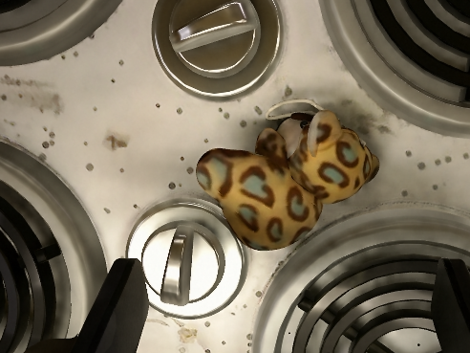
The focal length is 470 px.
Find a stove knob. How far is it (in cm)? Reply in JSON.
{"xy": [201, 44], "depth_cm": 18.1}
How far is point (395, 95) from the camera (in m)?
0.181
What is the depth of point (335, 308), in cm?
19.9
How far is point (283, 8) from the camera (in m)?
0.189
